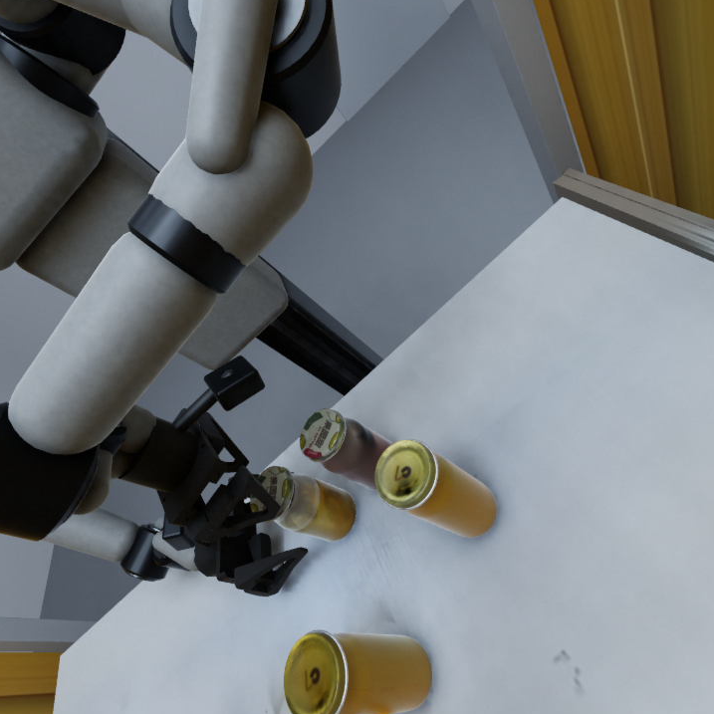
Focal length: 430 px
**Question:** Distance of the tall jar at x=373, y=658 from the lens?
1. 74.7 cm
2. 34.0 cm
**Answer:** 2.

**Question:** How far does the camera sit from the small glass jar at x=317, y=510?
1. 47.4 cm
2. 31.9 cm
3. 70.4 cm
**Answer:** 1.

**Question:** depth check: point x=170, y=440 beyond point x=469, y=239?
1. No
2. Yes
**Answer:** 1.

